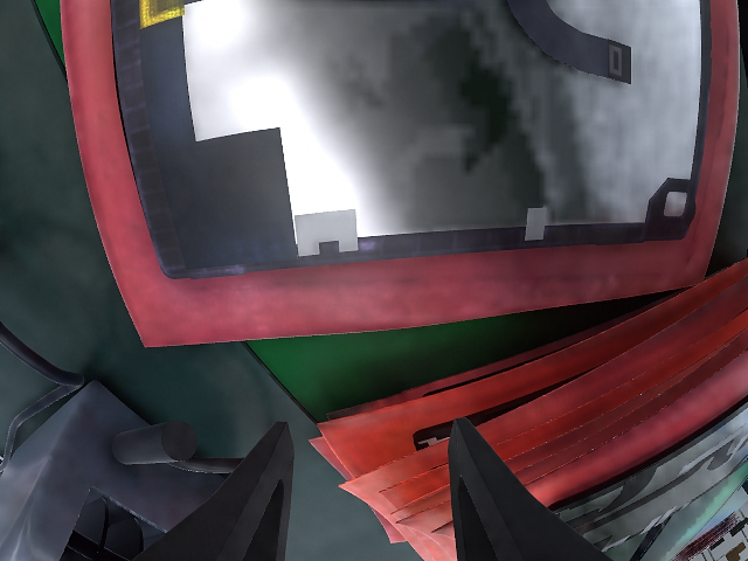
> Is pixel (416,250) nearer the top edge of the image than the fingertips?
Yes.
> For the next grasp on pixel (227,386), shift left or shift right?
To line up with pixel (227,386), the gripper must shift left.
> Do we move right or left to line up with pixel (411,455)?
To bring the tool in line with pixel (411,455), nudge it right.
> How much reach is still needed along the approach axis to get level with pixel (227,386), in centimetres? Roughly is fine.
Only counting the approach direction, pixel (227,386) is forward of the fingertip plane by 6 cm.
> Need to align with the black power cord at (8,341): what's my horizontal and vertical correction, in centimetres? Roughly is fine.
To aim the arm at the black power cord at (8,341), jog it 13 cm left and 2 cm up.
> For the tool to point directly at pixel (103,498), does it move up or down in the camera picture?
In the gripper's camera frame, the direction toward pixel (103,498) is down.
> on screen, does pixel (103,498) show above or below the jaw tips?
In the image, pixel (103,498) is below the jaw tips.
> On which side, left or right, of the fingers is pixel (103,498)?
Pixel (103,498) lies to the gripper's left.
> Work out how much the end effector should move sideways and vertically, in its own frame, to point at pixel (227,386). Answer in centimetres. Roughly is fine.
To center pixel (227,386) on the tool axis, the gripper moves 7 cm left and 4 cm down.
